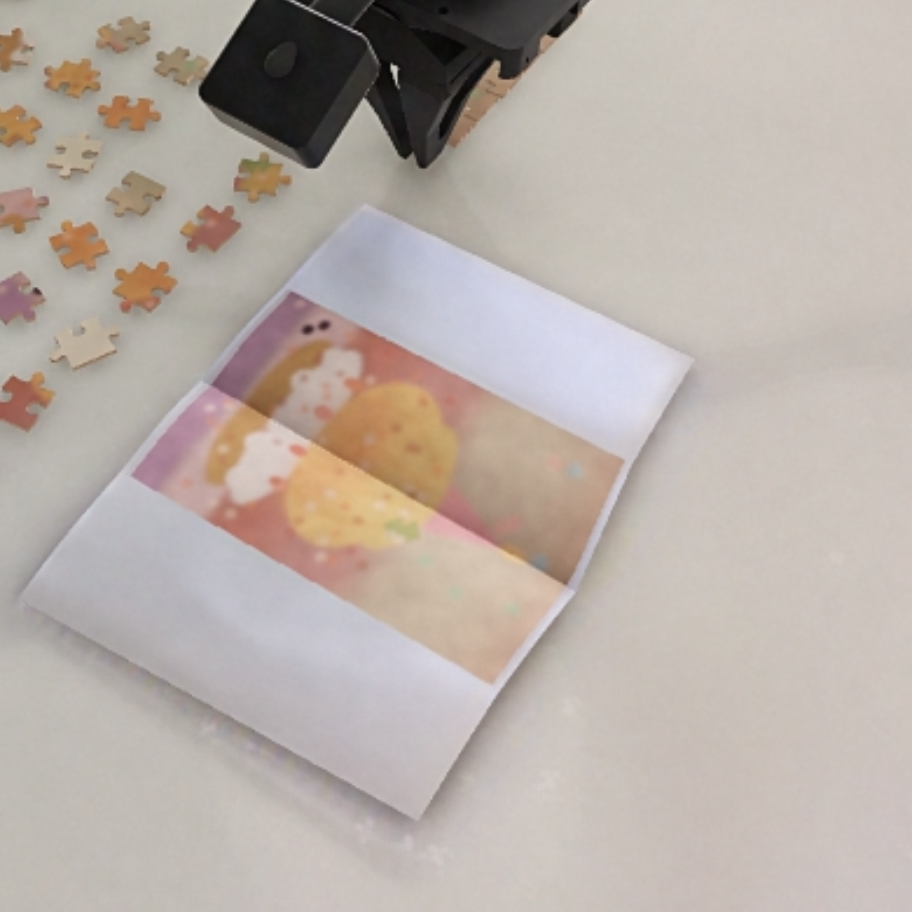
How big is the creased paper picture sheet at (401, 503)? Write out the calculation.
Actual size ≈ 15.1 cm
Edges: (193, 388), (570, 598)
Apparent size = √((570 - 193)² + (598 - 388)²) = 432 px
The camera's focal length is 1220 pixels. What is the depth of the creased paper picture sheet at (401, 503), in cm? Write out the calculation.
Depth = focal length · actual size / apparent size = 1220 · 15.1 / 432 = 42.6 cm
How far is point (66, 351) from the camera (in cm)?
44.4
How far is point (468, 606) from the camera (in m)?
0.386
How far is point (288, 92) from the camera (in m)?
0.373
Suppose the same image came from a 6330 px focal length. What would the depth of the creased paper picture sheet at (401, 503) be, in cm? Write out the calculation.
Depth = focal length · actual size / apparent size = 6330 · 15.1 / 432 = 221.3 cm
